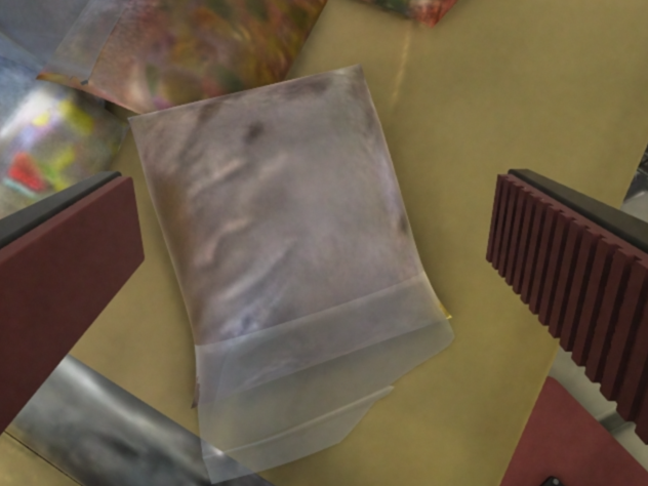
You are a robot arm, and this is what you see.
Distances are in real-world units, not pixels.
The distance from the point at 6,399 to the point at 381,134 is 18.1cm.
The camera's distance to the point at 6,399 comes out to 6.2cm.
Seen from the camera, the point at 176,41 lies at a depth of 22.3cm.
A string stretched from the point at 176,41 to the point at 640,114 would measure 24.0cm.
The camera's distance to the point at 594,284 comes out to 7.2cm.
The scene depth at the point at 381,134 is 21.4cm.
